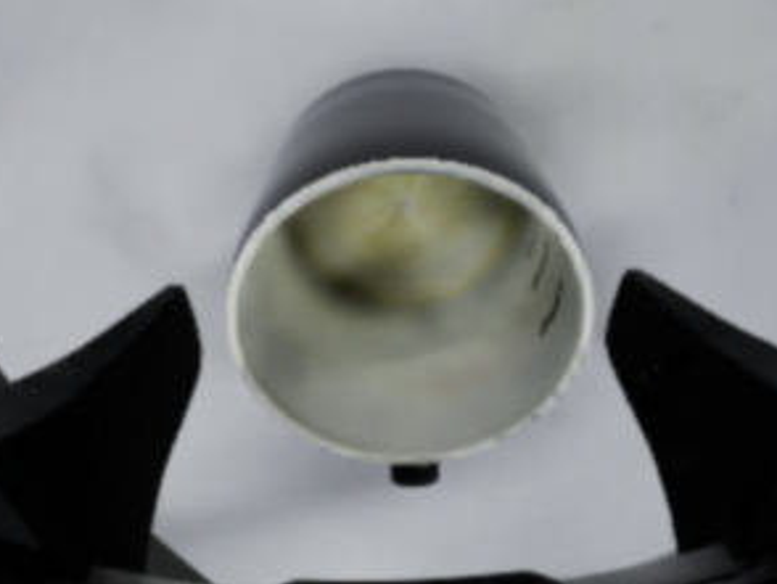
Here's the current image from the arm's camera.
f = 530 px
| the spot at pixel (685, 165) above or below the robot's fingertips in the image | Above. |
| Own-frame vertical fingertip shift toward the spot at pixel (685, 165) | Up. |
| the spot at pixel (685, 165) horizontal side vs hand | Right. |
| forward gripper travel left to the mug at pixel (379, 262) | 73 millimeters. |
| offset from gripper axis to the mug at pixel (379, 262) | Left by 7 millimeters, down by 25 millimeters. |
